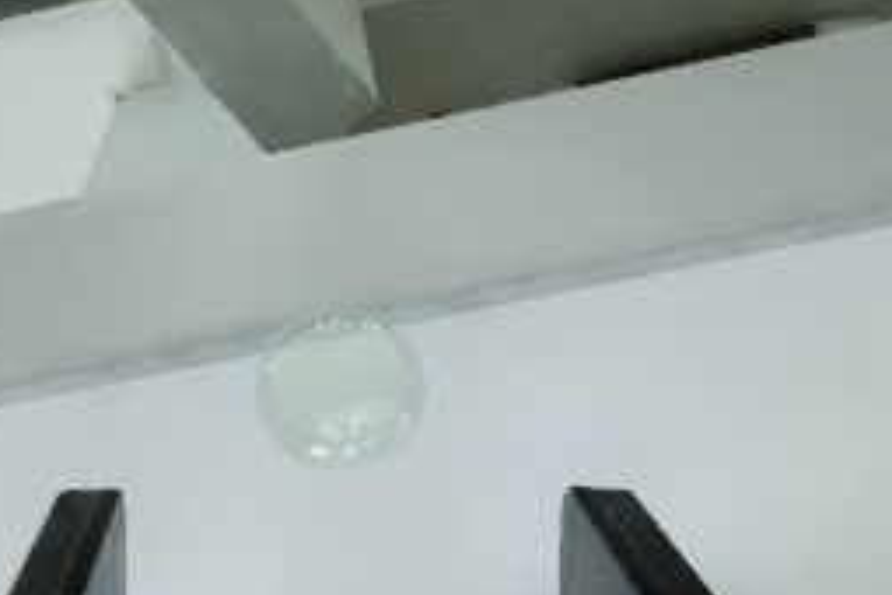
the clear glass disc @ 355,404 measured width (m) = 0.02
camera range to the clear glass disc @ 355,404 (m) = 0.15
